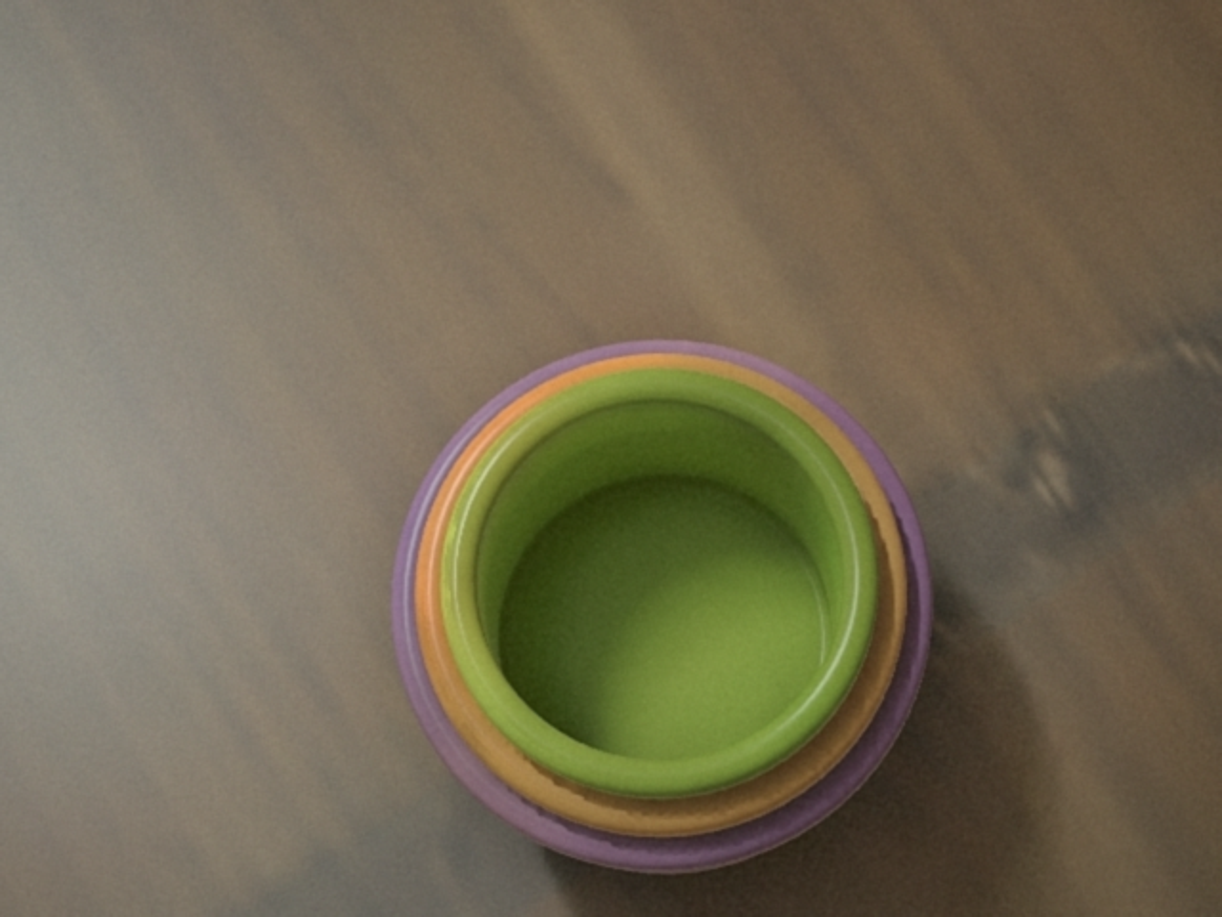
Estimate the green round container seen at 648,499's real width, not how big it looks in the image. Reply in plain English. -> Looks like 5.0 centimetres.
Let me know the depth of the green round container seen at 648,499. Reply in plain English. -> Depth: 42.4 centimetres.
